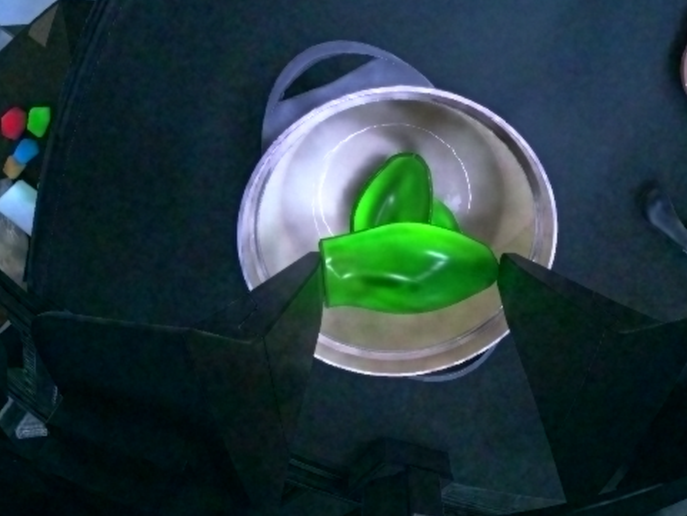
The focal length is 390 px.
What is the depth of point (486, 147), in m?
0.17
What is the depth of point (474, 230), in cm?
19.1
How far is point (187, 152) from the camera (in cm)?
18.0
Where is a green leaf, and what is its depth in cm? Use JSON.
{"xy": [390, 278], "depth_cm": 10.6}
